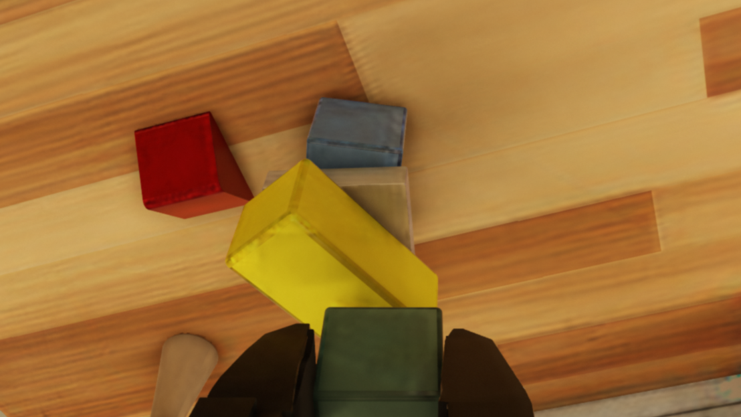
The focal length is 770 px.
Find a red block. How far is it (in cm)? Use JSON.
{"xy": [206, 180], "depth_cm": 25.7}
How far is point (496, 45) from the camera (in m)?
0.245
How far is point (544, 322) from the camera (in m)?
0.318
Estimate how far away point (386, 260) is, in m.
0.229
